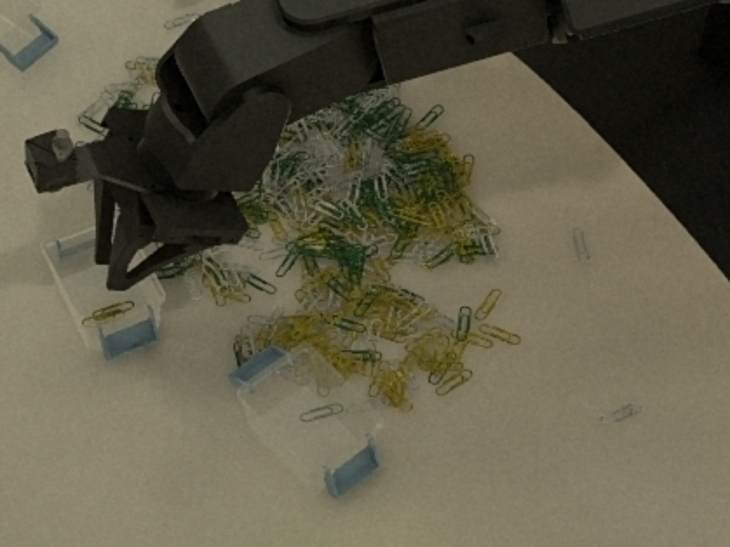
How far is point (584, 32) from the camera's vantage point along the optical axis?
1.059 metres

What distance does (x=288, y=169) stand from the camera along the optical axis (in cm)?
131.7

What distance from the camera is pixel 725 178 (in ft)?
5.833

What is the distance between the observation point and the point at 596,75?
6.055ft

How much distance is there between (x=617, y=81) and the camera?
6.045 ft

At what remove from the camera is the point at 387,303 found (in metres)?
1.256

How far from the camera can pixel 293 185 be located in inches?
51.39

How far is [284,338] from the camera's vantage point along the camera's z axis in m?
1.235
